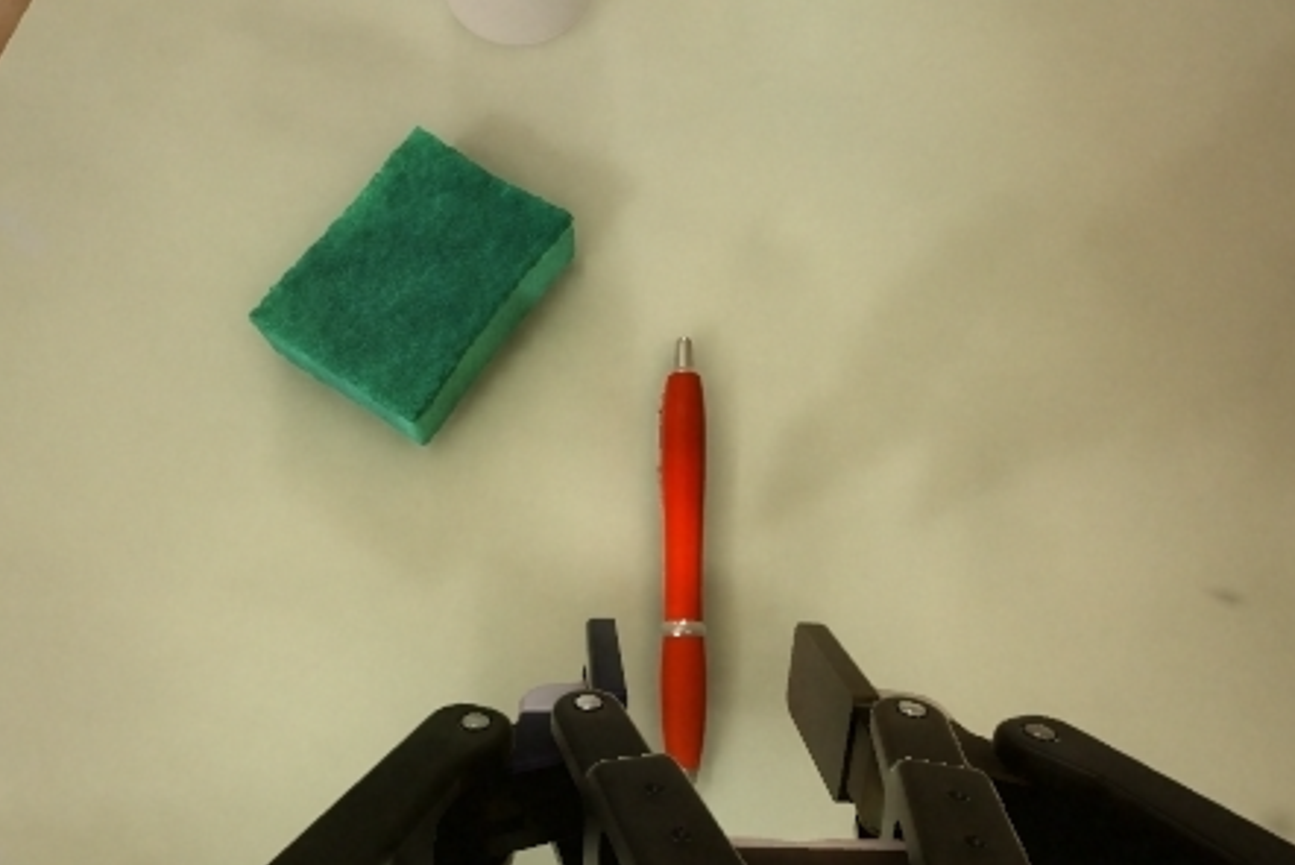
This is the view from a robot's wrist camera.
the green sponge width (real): 8.1 centimeters.
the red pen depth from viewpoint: 20.5 centimeters.
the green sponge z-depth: 21.4 centimeters.
